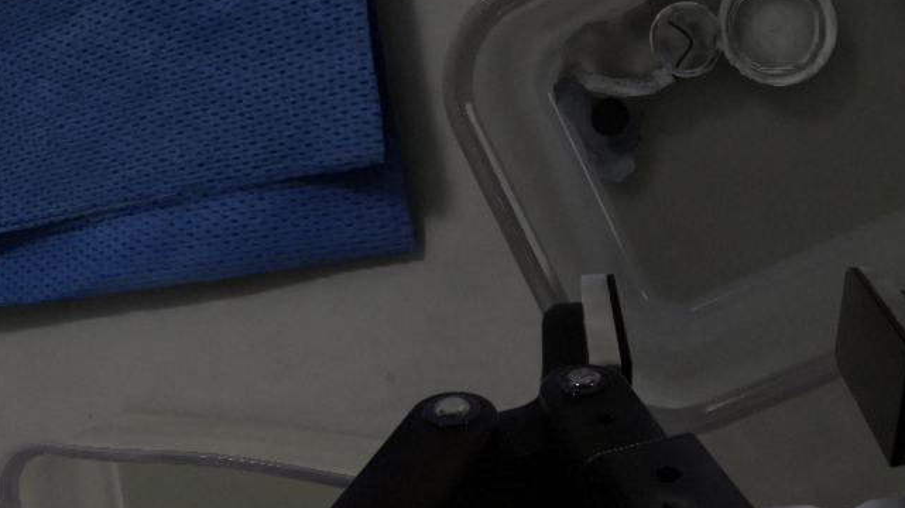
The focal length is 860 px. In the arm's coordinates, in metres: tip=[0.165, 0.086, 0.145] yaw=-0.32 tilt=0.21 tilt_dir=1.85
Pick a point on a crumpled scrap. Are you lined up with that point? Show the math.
Crumpled scrap: pixel (675, 20)
Going straight down, the gripper lands at: (707, 235)
Error right in the picture ≈ -0.008 m
Error up in the picture ≈ 0.060 m
Picture right, in the arm's axes = (cos(yaw), sin(yaw)) = (cos(-0.32), sin(-0.32)) = (0.949, -0.315)
Picture up, in the arm's axes = (-sin(yaw), cos(yaw)) = (0.315, 0.949)
Move = error right × picture right + error up × picture up = -0.008 × (0.949, -0.315) + 0.060 × (0.315, 0.949) = (0.011, 0.059) m
Target = tip + move = (0.165, 0.086) + (0.011, 0.059) = (0.176, 0.145) m
Length of the move = √(0.011² + 0.059²) = 0.060 m
Lined up (within 0.02 m)? 0.060 ≥ 0.02, so no
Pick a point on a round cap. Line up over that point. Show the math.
Round cap: pixel (760, 28)
Going straight down, the gripper lands at: (707, 235)
Error right in the picture ≈ 0.015 m
Error up in the picture ≈ 0.059 m
Picture right, in the arm's axes = (cos(yaw), sin(yaw)) = (cos(-0.32), sin(-0.32)) = (0.949, -0.315)
Picture up, in the arm's axes = (-sin(yaw), cos(yaw)) = (0.315, 0.949)
Move = error right × picture right + error up × picture up = 0.015 × (0.949, -0.315) + 0.059 × (0.315, 0.949) = (0.033, 0.051) m
Target = tip + move = (0.165, 0.086) + (0.033, 0.051) = (0.198, 0.137) m
Length of the move = √(0.033² + 0.051²) = 0.061 m
Lined up to begin with (within 0.02 m)? 0.061 ≥ 0.02, so no
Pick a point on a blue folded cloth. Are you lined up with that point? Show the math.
Blue folded cloth: pixel (136, 109)
Going straight down, the gripper lands at: (707, 235)
Error right in the picture ≈ -0.178 m
Error up in the picture ≈ 0.046 m
Picture right, in the arm's axes = (cos(yaw), sin(yaw)) = (cos(-0.32), sin(-0.32)) = (0.949, -0.315)
Picture up, in the arm's axes = (-sin(yaw), cos(yaw)) = (0.315, 0.949)
Move = error right × picture right + error up × picture up = -0.178 × (0.949, -0.315) + 0.046 × (0.315, 0.949) = (-0.154, 0.100) m
Target = tip + move = (0.165, 0.086) + (-0.154, 0.100) = (0.011, 0.186) m
Length of the move = √((-0.154)² + 0.100²) = 0.184 m
Lined up (within 0.02 m)? 0.184 ≥ 0.02, so no
